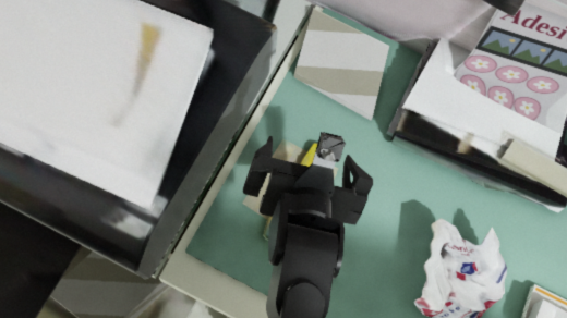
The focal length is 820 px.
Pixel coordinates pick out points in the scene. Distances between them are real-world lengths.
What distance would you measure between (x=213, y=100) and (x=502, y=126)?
1.368 ft

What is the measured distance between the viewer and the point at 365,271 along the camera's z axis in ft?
3.797

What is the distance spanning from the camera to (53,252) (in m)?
1.107

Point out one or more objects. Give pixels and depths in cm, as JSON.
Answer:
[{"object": "crumpled plastic bag", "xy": [448, 289], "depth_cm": 110.4}, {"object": "printed sheet", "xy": [532, 68], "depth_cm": 112.3}, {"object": "white sheets", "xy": [438, 71], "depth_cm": 119.7}]

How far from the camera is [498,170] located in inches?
46.11

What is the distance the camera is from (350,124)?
1.232 m

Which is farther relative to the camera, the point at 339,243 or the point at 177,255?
the point at 177,255

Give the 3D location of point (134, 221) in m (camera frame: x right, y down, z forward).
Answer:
(-0.183, 0.077, 1.014)

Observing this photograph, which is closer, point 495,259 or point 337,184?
point 495,259

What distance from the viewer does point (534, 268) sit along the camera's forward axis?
1.172 metres

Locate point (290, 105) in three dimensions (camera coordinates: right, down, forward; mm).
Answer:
(11, -81, 1237)

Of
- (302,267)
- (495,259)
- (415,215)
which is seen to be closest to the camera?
(302,267)

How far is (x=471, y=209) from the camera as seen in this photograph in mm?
1196

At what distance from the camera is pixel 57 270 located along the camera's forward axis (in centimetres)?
109.9

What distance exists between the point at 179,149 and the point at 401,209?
1.137ft

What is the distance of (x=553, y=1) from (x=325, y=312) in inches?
19.26

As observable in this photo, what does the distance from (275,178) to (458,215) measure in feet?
1.200

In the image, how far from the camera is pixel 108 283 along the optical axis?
60.01 inches
